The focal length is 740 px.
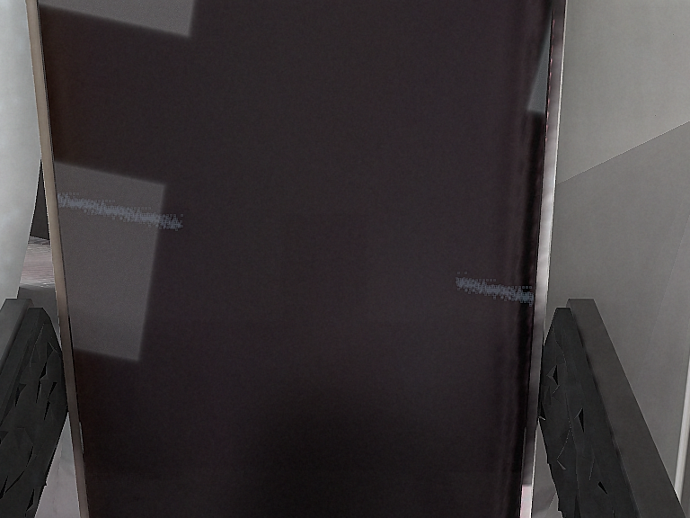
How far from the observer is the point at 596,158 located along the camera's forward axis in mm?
168

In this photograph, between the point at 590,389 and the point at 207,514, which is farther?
the point at 207,514

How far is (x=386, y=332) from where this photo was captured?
0.122 m

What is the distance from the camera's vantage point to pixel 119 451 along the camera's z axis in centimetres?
12.7

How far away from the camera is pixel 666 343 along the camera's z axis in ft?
0.592

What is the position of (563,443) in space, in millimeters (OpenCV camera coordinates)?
(34, 29, 116)

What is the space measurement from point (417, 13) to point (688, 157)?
3.57 inches

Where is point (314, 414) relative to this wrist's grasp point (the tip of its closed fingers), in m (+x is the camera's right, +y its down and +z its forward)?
(0.002, 0.011, -0.001)

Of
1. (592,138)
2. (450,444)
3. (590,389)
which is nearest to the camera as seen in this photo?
(590,389)

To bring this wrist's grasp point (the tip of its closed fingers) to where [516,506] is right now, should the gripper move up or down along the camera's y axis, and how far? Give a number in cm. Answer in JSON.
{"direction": "down", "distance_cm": 2.8}

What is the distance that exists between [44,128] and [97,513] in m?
0.067

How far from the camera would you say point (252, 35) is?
0.360ft

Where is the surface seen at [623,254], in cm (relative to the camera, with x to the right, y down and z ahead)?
(6.5, -0.1, 17.4)

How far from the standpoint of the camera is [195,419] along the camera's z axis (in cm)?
12.6

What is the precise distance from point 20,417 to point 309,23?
7.3cm

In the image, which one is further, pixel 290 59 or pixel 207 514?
pixel 207 514

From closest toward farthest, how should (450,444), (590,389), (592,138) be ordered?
(590,389), (450,444), (592,138)

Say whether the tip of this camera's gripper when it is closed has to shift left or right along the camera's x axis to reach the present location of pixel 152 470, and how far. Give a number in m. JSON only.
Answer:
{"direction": "left", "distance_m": 0.026}

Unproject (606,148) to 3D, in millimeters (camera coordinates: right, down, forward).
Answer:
(59, -25, 168)

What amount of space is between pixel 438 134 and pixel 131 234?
0.166ft

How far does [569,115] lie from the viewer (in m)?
0.166

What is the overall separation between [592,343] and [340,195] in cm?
4.5

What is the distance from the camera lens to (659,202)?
171 mm

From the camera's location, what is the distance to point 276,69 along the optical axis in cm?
11.1

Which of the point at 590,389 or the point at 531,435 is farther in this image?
the point at 531,435

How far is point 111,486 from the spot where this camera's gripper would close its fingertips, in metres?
0.041

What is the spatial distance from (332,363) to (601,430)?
4.3 centimetres
